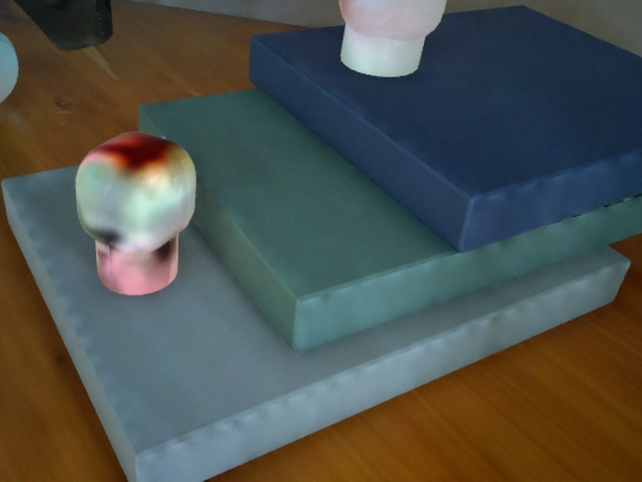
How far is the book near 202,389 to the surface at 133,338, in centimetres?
3.4 centimetres
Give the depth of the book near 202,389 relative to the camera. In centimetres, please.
22.9 centimetres
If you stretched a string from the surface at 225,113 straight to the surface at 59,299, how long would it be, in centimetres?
12.5 centimetres
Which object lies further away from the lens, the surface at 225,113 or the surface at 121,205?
The surface at 225,113
